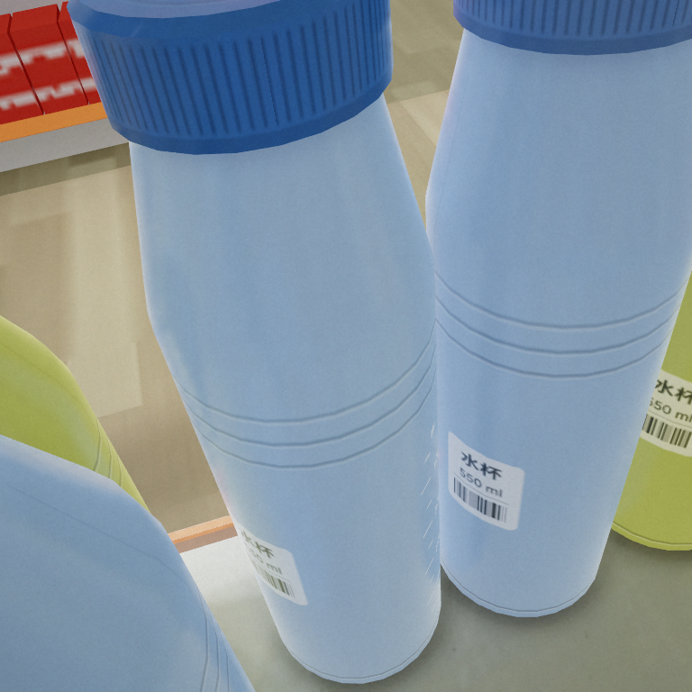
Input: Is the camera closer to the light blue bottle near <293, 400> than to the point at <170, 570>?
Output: No.
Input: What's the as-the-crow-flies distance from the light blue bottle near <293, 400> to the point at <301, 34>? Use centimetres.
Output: 6.9
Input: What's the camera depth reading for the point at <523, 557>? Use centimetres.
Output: 23.0
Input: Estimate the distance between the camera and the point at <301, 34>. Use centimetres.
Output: 9.9
